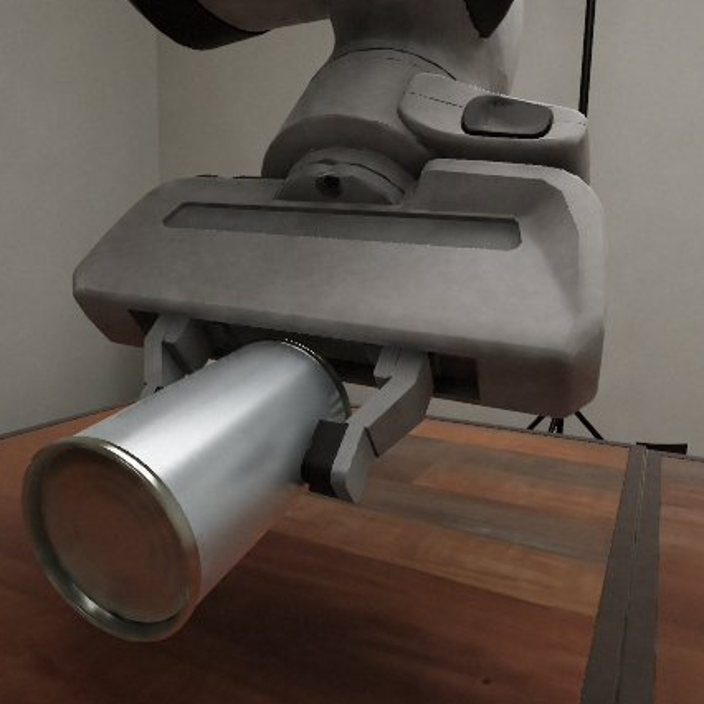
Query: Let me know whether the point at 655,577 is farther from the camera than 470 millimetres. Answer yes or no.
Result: No
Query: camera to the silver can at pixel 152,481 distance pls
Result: Looks like 133 millimetres.
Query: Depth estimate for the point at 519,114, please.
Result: I'd say 221 millimetres.
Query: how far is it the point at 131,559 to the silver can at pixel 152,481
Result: I'd say 28 millimetres.
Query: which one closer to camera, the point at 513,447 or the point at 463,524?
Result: The point at 463,524 is closest.
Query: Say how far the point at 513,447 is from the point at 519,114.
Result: That's roughly 320 millimetres.
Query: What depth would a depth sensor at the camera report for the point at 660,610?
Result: Close to 271 millimetres.
